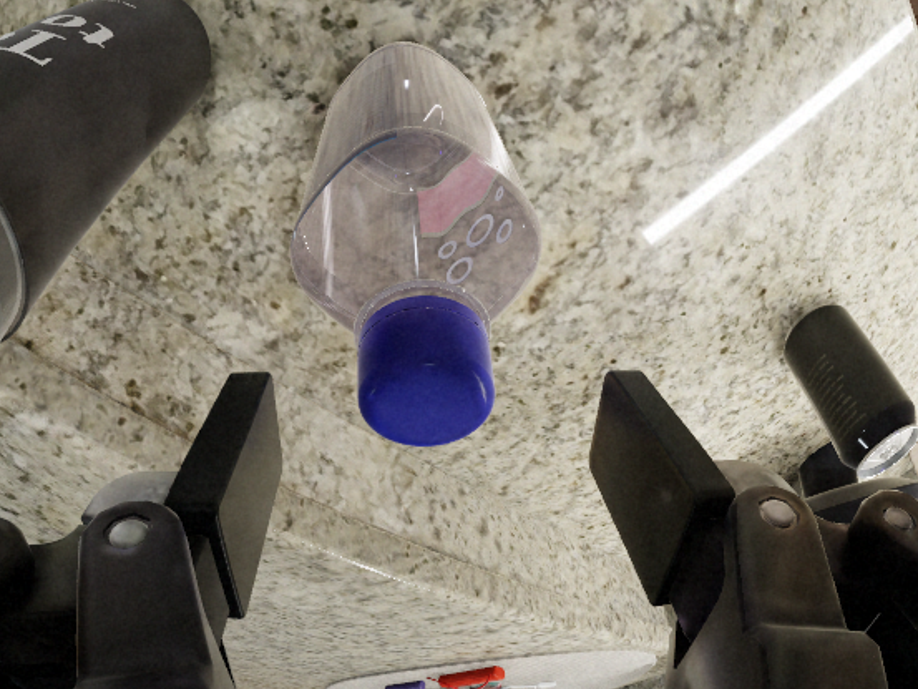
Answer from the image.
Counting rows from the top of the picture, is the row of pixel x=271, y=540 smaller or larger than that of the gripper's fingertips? Larger.
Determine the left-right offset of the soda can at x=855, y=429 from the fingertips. Right by 0.287 metres.
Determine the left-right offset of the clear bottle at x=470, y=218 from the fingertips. Right by 0.011 metres.
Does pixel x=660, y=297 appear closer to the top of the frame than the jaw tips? Yes.
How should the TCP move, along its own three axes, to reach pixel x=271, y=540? Left by 0.075 metres; down by 0.171 metres; forward by 0.133 metres.
